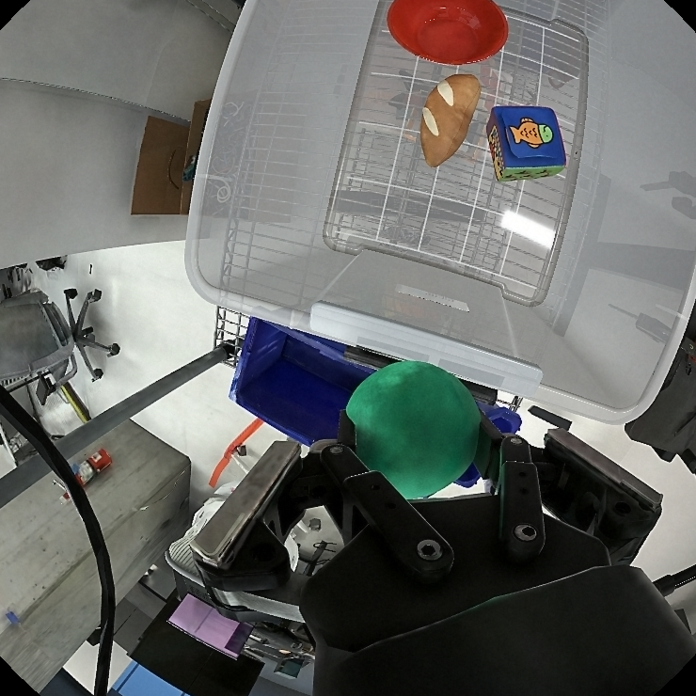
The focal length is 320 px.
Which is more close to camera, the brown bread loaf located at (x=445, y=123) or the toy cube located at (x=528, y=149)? toy cube
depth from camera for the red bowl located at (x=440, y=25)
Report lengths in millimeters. 282
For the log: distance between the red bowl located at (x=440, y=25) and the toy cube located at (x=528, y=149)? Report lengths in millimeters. 259
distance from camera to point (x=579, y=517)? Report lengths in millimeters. 86
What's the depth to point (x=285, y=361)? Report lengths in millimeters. 517
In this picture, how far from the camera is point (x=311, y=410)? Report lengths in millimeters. 449
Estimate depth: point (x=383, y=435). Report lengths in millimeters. 129
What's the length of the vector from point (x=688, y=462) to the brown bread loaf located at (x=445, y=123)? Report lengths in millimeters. 685
